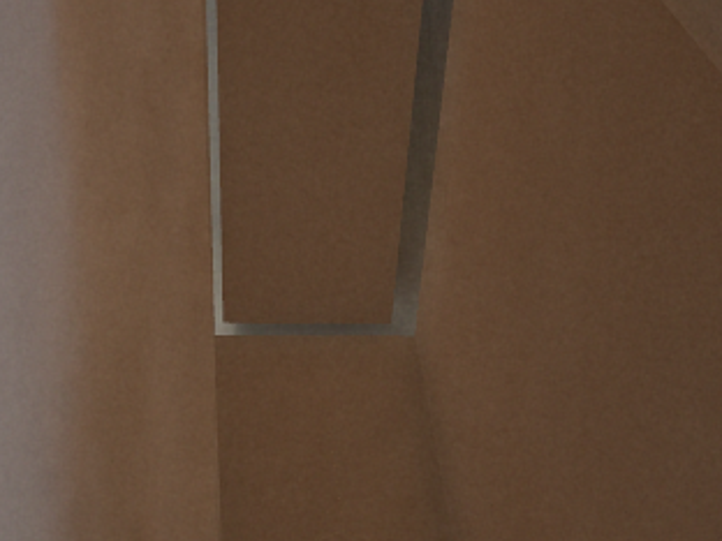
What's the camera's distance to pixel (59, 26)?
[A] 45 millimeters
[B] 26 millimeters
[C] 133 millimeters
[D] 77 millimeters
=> B
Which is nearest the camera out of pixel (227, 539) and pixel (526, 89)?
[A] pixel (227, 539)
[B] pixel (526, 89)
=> B
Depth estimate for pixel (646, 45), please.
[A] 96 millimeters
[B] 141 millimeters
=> B
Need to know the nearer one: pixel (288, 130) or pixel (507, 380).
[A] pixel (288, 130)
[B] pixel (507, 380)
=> B
